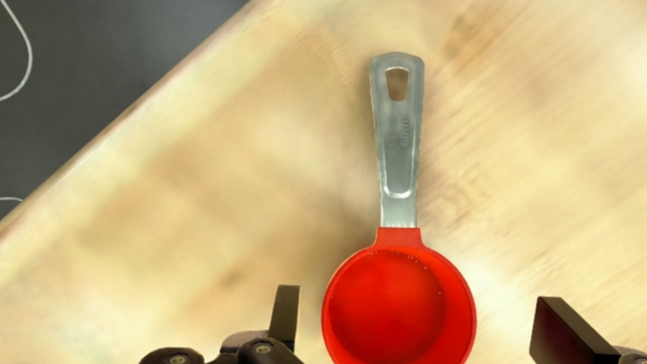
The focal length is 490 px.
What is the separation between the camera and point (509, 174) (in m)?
0.20

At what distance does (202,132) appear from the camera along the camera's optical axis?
0.630 ft

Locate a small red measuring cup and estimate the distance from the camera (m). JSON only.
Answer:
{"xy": [403, 325], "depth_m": 0.196}

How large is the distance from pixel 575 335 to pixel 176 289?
0.15 metres

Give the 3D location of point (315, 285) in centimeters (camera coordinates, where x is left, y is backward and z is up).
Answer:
(0.4, -20.4, -4.4)

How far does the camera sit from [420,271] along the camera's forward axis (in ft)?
0.65

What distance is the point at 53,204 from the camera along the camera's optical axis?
0.20m

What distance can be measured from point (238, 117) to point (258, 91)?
0.50 inches

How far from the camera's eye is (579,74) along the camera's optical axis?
18.8 cm

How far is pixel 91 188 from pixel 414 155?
0.13 metres

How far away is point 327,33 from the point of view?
0.608ft

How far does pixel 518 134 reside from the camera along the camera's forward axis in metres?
0.19

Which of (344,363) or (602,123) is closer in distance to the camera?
(344,363)

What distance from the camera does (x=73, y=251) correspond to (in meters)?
0.20

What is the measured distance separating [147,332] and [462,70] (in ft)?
0.55

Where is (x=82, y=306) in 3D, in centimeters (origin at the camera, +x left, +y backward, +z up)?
(10.3, -20.6, -5.3)

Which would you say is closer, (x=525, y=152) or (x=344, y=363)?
(x=344, y=363)
